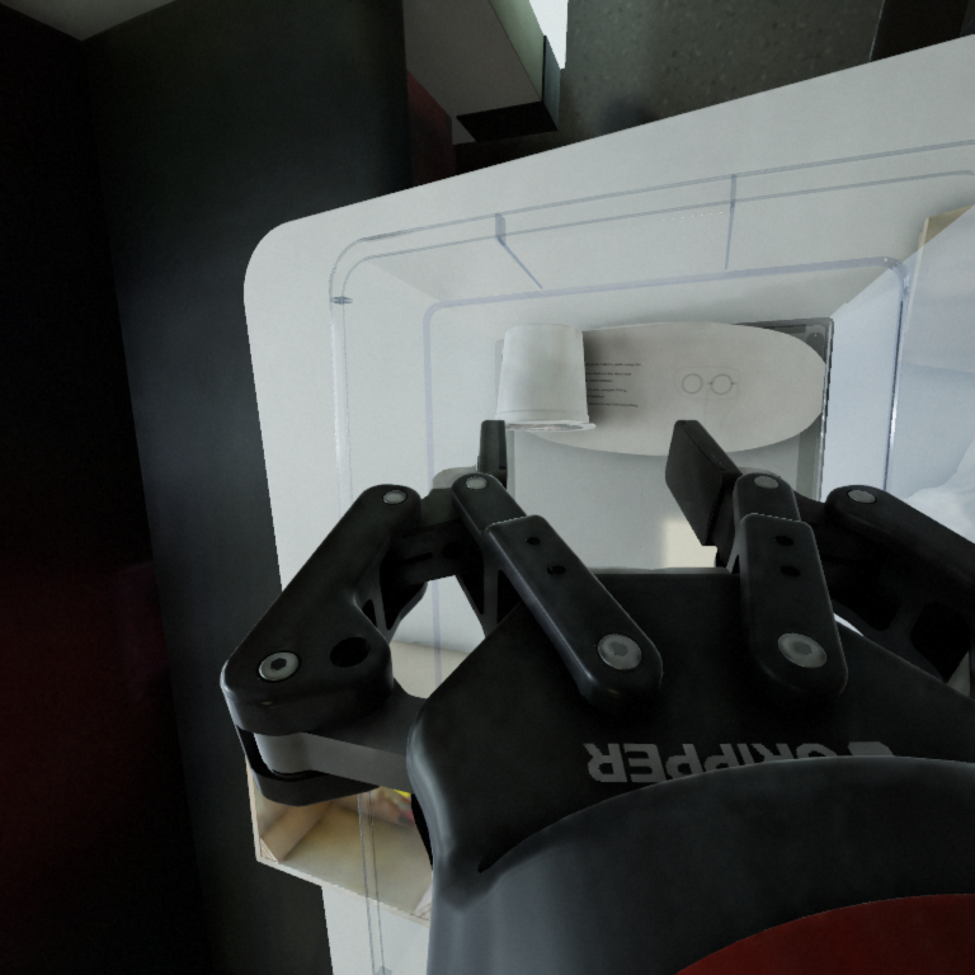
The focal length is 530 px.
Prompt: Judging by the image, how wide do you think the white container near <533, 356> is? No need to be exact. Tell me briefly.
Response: Approximately 0.04 m.

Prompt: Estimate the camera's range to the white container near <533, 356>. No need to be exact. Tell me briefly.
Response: The camera is 0.24 m from the white container near <533, 356>.

